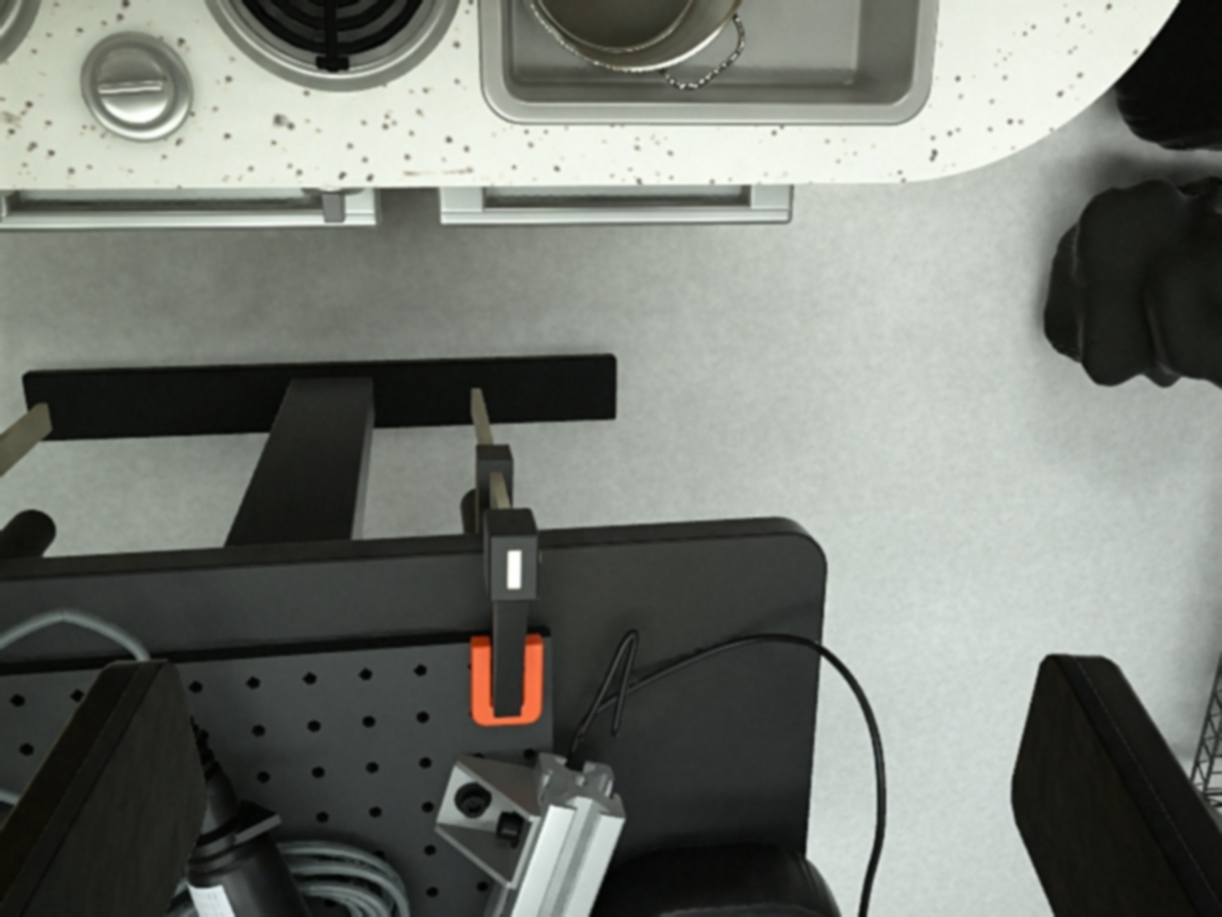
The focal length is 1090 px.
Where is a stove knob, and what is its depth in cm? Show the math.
Pixel: (156, 78)
Opposite edges: (99, 124), (174, 49)
Size in pixels = √((174 - 99)² + (124 - 49)²) = 106 px
Actual size ≈ 5.3 cm
Depth = focal length × actual size / size in pixels = 1090 × 5.3 / 106 = 54.5 cm
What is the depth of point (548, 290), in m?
1.190
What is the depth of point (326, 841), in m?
0.526
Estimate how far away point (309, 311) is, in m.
1.157
